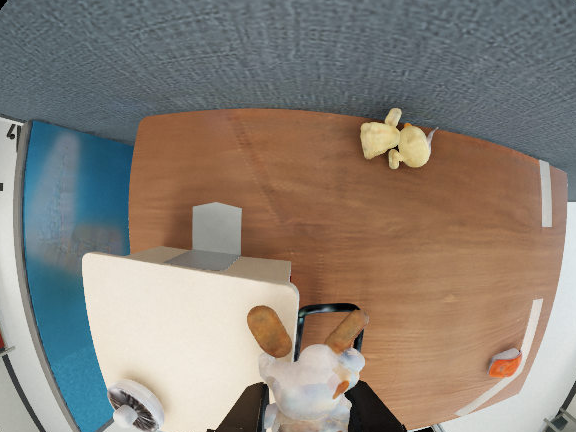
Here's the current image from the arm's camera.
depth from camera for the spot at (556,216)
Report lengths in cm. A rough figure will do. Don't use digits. twenty-one centimetres
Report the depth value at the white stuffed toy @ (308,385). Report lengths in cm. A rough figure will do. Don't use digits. eight centimetres
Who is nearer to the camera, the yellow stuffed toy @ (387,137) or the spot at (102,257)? the spot at (102,257)
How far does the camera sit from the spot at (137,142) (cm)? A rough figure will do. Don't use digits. twenty-three centimetres
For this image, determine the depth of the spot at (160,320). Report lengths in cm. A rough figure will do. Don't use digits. thirteen centimetres
